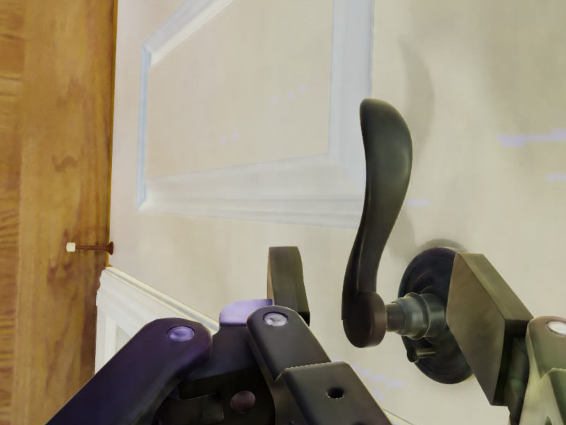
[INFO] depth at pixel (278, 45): 49 centimeters.
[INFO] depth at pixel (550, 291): 25 centimeters.
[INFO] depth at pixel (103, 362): 104 centimeters.
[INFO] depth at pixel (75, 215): 110 centimeters.
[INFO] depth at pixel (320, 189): 44 centimeters.
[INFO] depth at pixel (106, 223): 112 centimeters.
